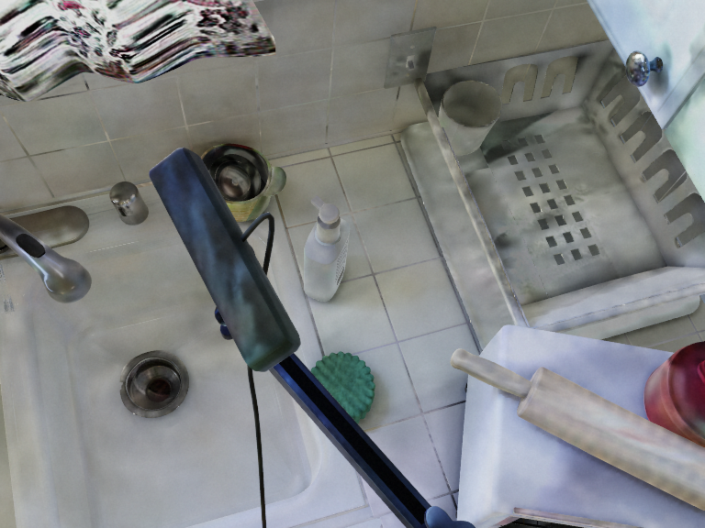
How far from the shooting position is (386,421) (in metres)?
1.01

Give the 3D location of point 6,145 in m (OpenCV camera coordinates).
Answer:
(-0.466, -0.160, 0.980)

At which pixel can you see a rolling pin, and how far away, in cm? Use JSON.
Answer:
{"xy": [643, 452], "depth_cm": 75.2}

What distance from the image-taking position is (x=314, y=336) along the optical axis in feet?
3.46

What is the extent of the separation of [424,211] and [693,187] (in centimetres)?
39.9

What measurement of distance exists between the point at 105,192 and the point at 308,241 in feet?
1.22

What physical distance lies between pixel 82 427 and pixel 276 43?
0.67m

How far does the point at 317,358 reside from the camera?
3.411 feet

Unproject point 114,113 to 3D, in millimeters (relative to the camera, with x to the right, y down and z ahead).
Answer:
(-323, -205, 985)

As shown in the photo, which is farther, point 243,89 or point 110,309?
point 110,309

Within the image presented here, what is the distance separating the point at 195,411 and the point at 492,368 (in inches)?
23.34

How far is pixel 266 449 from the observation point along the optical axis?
1.17 meters

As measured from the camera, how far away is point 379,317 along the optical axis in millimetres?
1076

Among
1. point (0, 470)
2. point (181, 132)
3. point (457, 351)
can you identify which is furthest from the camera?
point (0, 470)

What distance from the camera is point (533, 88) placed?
1.23 metres

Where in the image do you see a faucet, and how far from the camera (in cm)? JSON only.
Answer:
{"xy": [63, 274], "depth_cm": 85.7}

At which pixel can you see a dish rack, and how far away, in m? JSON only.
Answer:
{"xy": [662, 269], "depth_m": 1.112}

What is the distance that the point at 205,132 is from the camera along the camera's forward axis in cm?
108.0

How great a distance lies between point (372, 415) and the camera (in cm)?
101.0

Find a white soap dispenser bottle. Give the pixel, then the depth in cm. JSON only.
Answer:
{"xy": [322, 259], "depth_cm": 96.3}

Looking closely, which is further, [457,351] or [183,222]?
[457,351]
